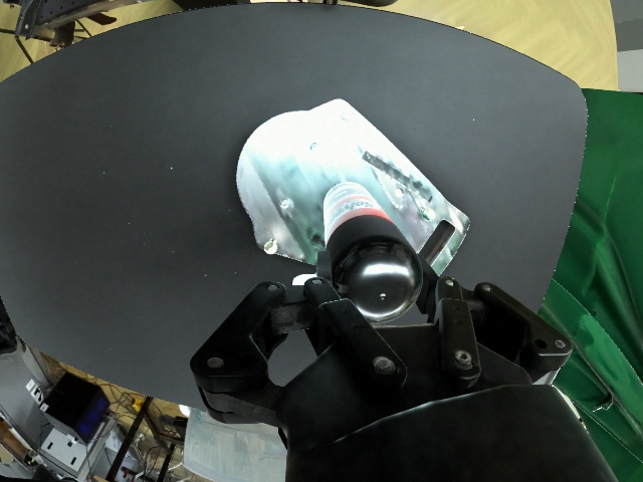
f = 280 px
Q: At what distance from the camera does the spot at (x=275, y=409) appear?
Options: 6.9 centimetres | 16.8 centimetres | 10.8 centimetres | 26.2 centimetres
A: 6.9 centimetres
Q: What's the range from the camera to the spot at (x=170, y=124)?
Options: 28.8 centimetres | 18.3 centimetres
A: 28.8 centimetres
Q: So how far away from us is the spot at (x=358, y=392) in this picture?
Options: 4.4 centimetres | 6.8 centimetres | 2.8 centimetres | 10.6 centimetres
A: 6.8 centimetres
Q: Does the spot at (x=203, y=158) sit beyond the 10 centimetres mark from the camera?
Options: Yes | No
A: Yes
